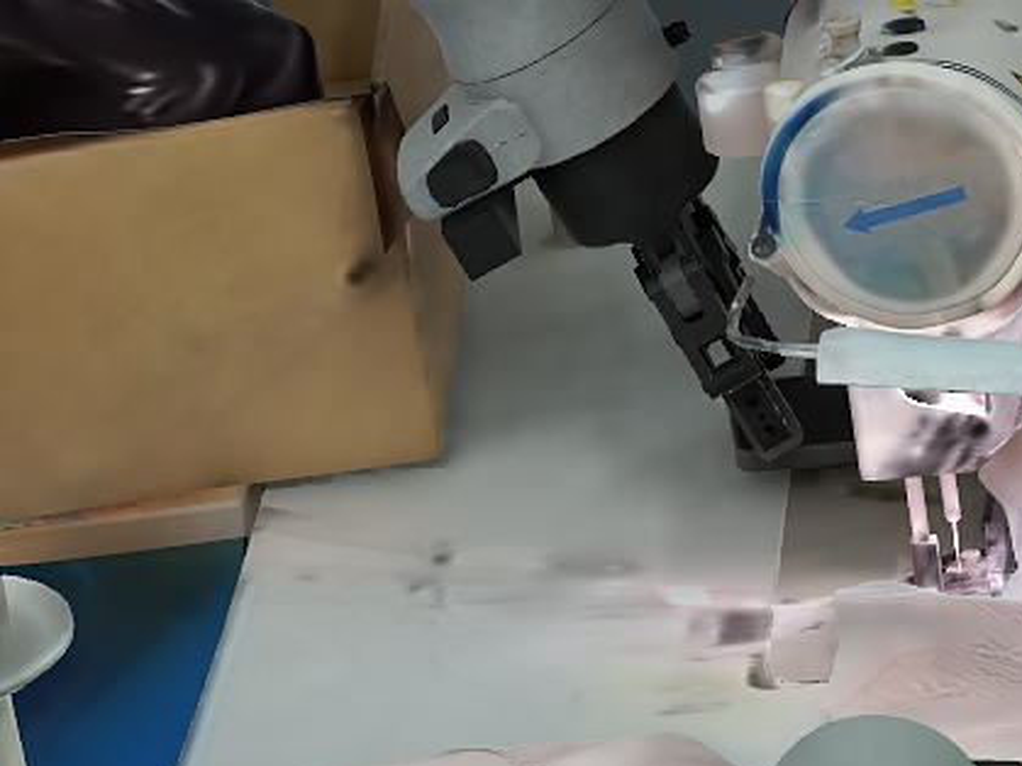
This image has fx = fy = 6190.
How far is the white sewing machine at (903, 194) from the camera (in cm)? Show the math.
Actual size ≈ 11.0 cm
Opposite edges: (846, 310), (963, 75)
Apparent size = √((963 − 846)² + (310 − 75)²) = 263 px
Depth = focal length × actual size ÷ apparent size = 6190 × 11.0 ÷ 263 = 258.9 cm
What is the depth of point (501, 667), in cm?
258.1
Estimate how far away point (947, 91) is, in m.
2.437
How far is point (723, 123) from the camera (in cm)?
258.0
